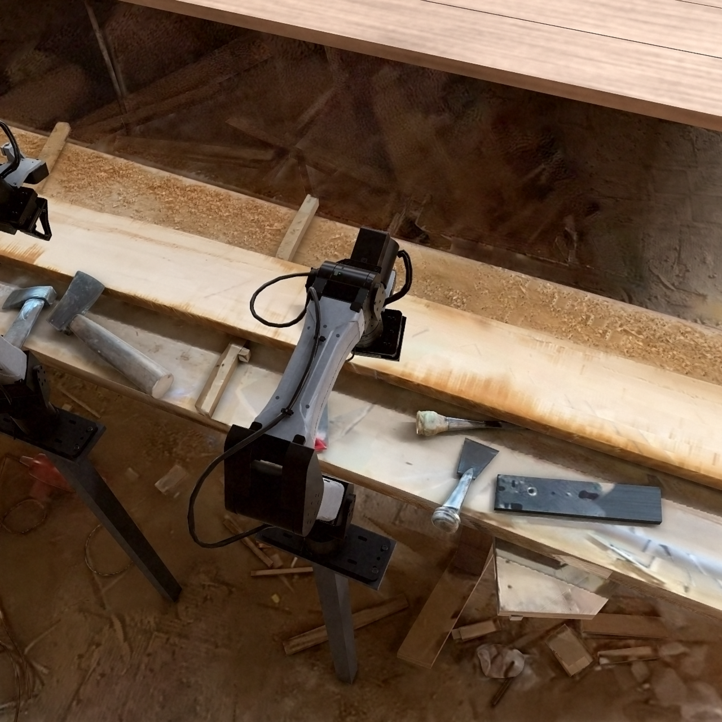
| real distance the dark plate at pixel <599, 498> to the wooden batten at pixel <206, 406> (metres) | 0.7 |
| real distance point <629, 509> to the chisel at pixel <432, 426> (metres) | 0.4 |
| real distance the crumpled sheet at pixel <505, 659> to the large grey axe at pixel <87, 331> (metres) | 1.3 |
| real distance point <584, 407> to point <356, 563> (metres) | 0.5 |
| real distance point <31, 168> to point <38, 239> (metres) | 0.4 |
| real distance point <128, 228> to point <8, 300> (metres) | 0.3 |
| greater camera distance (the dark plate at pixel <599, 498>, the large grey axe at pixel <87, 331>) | large grey axe |
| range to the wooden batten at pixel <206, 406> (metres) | 1.3 |
